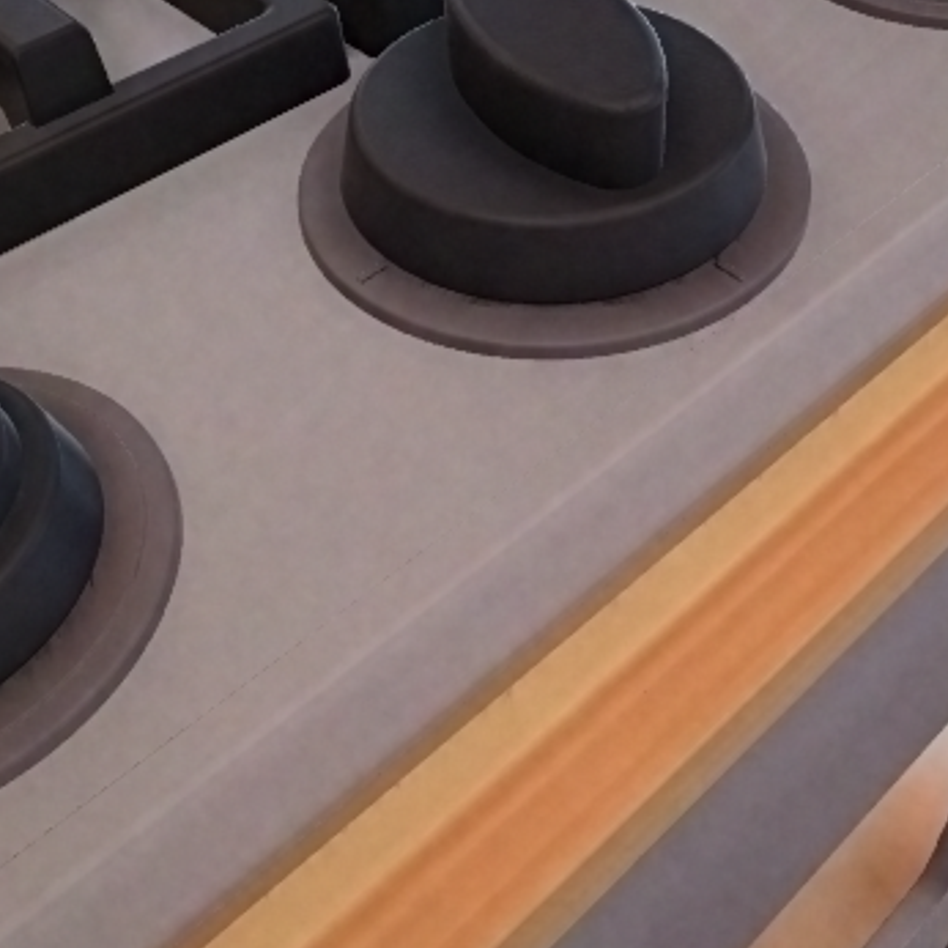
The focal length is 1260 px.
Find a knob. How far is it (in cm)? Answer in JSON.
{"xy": [491, 165], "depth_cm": 12.8}
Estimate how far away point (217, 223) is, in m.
0.143
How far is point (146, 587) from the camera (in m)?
0.105
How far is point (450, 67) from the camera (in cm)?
14.0
